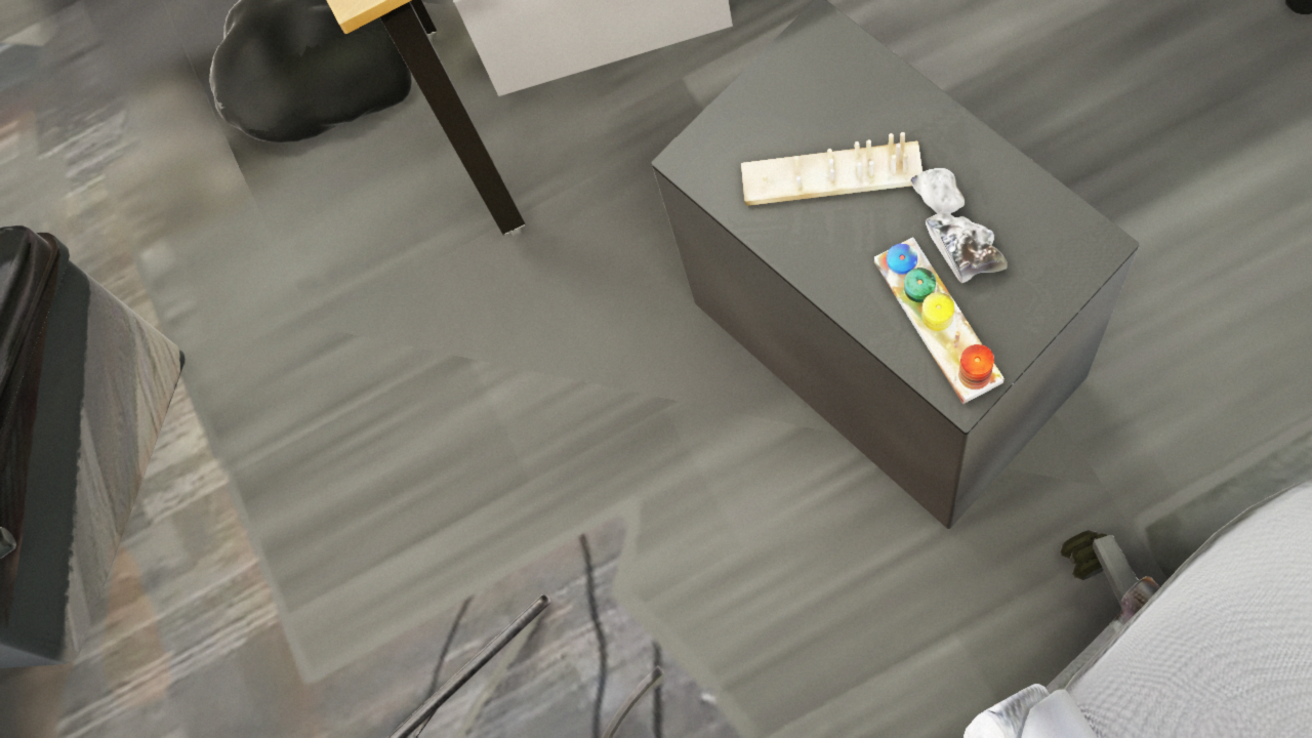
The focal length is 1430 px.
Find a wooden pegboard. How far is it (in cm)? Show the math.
Location: (890, 172)
Endpoints: (743, 179), (920, 157)
Size in the image = sqrt((920 - 743)^2 + (179 - 157)^2) = 178 px
Real size ≈ 21.5 cm
Depth = focal length * real size / size in the image = 1430 * 21.5 / 178 = 172.7 cm
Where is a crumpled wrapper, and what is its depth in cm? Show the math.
Location: (947, 198)
Endpoints: (921, 172), (985, 272)
Size in the image = sqrt((985 - 921)^2 + (272 - 172)^2) = 119 px
Real size ≈ 14.4 cm
Depth = focal length * real size / size in the image = 1430 * 14.4 / 119 = 173.0 cm
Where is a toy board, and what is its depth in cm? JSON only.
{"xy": [957, 336], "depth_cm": 160.0}
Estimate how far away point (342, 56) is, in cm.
237.1
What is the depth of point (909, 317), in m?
1.660
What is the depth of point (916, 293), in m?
1.641
